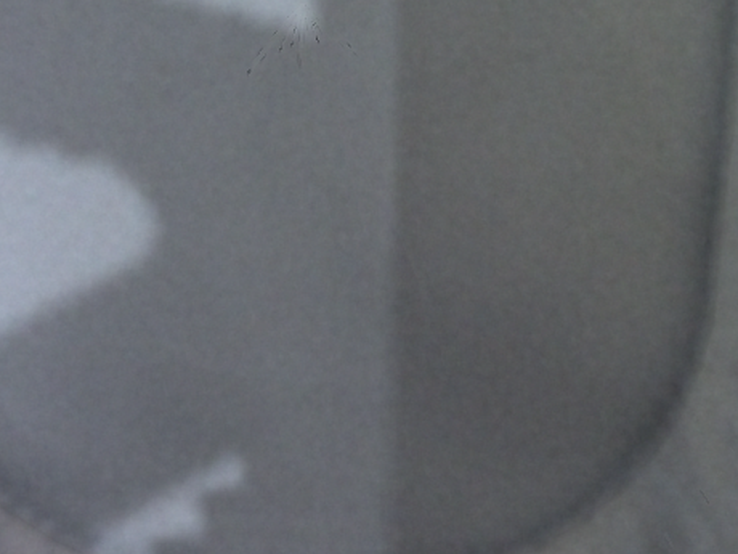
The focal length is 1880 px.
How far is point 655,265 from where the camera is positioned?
0.110 metres

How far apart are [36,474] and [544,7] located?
0.137 feet

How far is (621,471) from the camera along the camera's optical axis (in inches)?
4.52

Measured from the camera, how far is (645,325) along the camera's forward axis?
0.111 m

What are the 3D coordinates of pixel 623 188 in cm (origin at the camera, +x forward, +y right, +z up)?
(10.8, 1.5, 0.5)

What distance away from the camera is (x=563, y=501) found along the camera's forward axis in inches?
4.56

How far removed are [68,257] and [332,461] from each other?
20 millimetres

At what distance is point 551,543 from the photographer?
116 millimetres

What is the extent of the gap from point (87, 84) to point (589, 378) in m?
0.034

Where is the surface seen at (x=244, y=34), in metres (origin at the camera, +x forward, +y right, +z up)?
(0.105, -0.007, 0.013)

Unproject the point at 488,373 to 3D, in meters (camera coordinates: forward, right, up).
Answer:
(0.113, 0.007, -0.006)

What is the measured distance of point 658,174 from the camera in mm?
108

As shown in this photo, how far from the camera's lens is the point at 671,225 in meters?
0.109

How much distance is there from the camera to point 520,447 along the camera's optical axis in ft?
0.375

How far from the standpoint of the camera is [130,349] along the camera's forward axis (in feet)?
0.367
